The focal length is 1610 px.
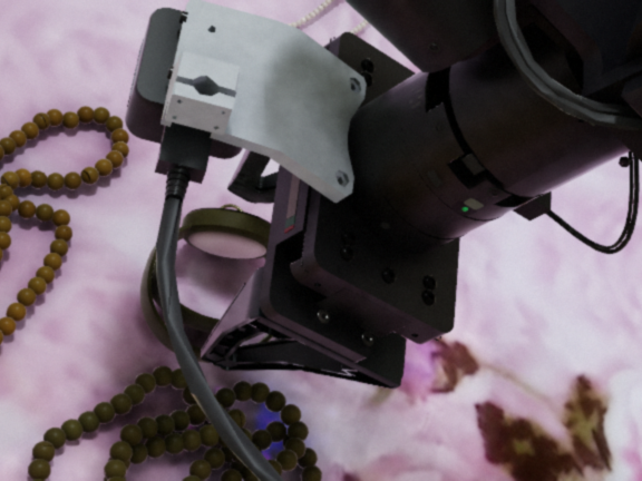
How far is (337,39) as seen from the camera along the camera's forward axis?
58.5 centimetres

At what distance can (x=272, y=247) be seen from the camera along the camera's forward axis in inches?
21.84

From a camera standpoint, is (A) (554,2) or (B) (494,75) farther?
(B) (494,75)

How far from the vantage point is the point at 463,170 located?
529 millimetres

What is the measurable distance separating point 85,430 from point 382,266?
0.479ft

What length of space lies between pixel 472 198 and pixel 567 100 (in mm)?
78

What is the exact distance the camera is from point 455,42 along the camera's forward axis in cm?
48.4

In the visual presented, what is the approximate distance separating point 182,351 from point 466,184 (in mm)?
109

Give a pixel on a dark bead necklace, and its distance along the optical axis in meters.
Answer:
(126, 449), 0.615 meters

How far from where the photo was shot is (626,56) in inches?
17.96

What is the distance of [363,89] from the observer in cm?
56.8

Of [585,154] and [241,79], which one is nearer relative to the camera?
[585,154]

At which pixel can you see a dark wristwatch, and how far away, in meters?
[221, 224], 0.648 meters

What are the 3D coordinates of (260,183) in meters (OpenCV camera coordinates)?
(-0.025, -0.023, 0.660)

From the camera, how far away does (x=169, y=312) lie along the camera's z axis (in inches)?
19.77

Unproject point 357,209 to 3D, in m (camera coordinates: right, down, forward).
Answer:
(0.012, -0.011, 0.554)

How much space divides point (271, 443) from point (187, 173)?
0.516 feet

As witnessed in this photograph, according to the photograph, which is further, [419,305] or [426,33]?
[419,305]

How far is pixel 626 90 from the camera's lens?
44.9 cm
